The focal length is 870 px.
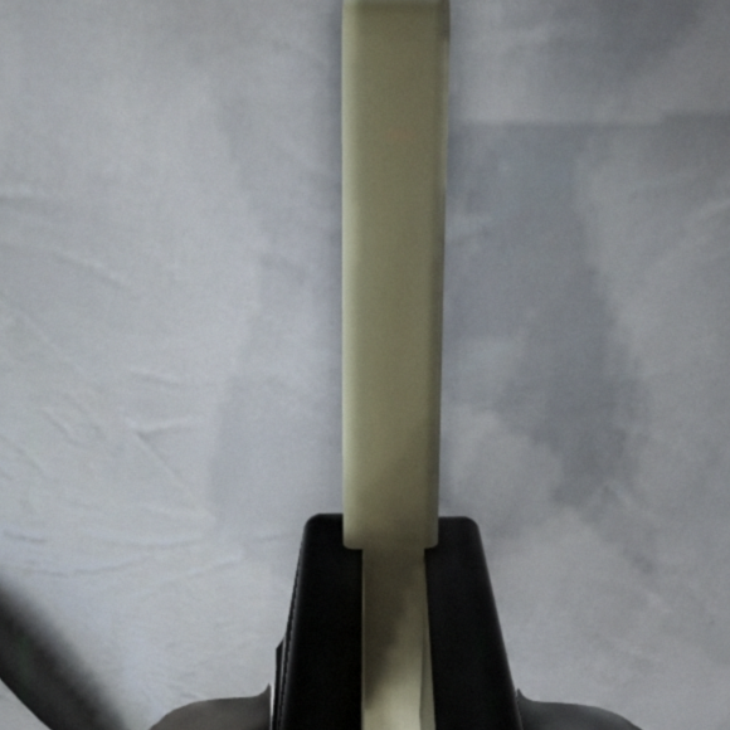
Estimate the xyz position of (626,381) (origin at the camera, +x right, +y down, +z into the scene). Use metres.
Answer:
(0.037, 0.002, 0.121)

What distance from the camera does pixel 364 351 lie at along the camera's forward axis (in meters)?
0.088

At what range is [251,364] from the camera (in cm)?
12.0

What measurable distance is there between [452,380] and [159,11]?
0.060 meters

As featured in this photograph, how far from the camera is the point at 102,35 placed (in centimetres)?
9.8

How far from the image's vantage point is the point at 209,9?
9.8 cm

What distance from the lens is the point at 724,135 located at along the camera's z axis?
107 mm

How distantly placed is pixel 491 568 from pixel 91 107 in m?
0.087

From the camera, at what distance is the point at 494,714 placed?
0.232 feet

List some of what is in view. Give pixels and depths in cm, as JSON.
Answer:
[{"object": "cream spoon", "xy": [380, 219], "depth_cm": 8.5}]

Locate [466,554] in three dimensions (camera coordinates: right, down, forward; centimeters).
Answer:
(1.1, 2.0, 9.1)

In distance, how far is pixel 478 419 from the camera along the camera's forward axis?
12.4 centimetres

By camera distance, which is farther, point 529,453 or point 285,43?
point 529,453

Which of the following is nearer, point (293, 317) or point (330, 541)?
point (330, 541)

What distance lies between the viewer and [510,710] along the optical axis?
72 mm

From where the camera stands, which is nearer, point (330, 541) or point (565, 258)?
point (330, 541)

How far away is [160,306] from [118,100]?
0.089 feet
